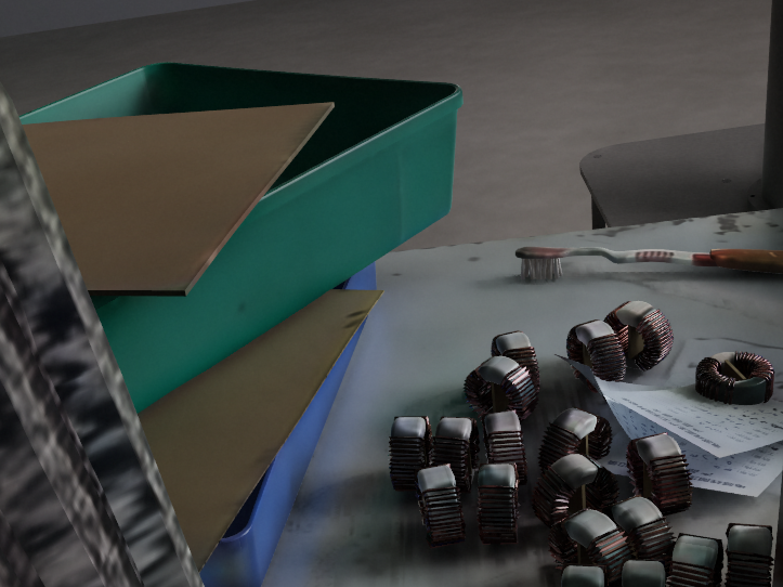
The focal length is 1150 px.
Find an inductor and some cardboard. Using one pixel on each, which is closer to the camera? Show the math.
Inductor: at (495, 482), depth ≈ 49.5 cm
Cardboard: at (200, 417), depth ≈ 55.5 cm
Comparison: 49.5 < 55.5
Closer: inductor
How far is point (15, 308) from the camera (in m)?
0.361
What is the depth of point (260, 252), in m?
0.599
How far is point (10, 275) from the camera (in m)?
0.360
